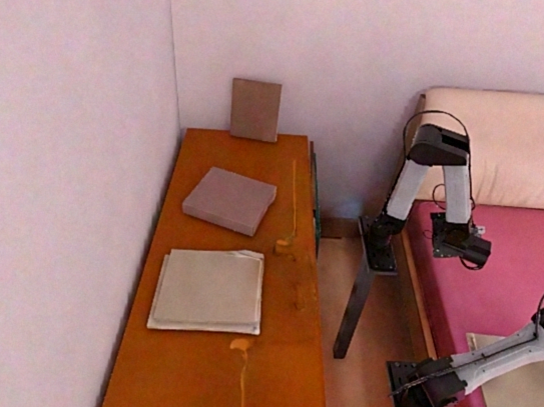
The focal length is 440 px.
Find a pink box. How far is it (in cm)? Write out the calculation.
Position in the image: (239, 198)
Edges: (194, 188), (265, 211)
Size in the image = √((265 − 194)² + (211 − 188)²) = 75 px
True size ≈ 24.9 cm
Distance from the camera = focal length × true size ÷ size in the image = 440 × 24.9 ÷ 75 = 146.1 cm
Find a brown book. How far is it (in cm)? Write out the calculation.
Position in the image: (259, 101)
Edges: (231, 107), (279, 112)
Size in the image = √((279 − 231)² + (112 − 107)²) = 48 px
True size ≈ 18.6 cm
Distance from the camera = focal length × true size ÷ size in the image = 440 × 18.6 ÷ 48 = 170.5 cm
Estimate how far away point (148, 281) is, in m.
1.193
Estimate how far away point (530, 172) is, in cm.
166.6
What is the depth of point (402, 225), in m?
1.162
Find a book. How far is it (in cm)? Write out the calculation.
Position in the image: (238, 279)
Edges: (162, 283), (261, 287)
Size in the image = √((261 − 162)² + (287 − 283)²) = 99 px
True size ≈ 26.3 cm
Distance from the camera = focal length × true size ÷ size in the image = 440 × 26.3 ÷ 99 = 116.9 cm
